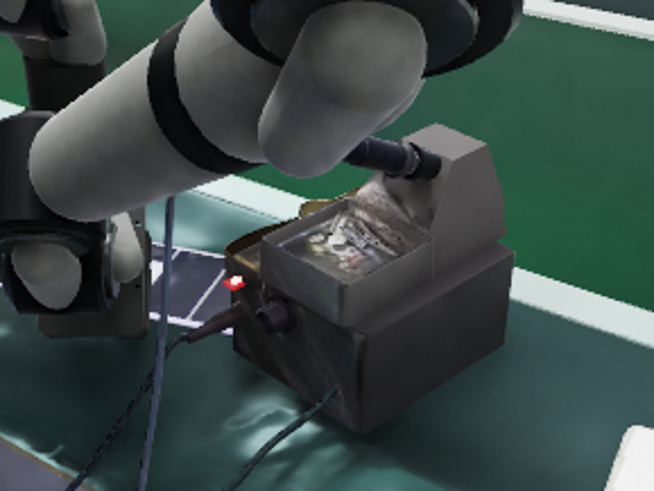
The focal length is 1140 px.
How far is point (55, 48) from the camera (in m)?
0.772
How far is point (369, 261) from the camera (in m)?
0.672
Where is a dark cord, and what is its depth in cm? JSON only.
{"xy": [141, 480], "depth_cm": 62.1}
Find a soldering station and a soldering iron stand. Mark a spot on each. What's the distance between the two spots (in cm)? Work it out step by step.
Soldering station: at (311, 345), depth ≈ 68.3 cm
Soldering iron stand: at (324, 259), depth ≈ 67.5 cm
Gap across the image ≈ 5.2 cm
Depth gap = 68.3 - 67.5 = 0.8 cm
Total distance = √(gap across the image² + depth gap²) = √(5.2² + 0.8²) = 5.3 cm
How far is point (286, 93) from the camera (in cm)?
33.9
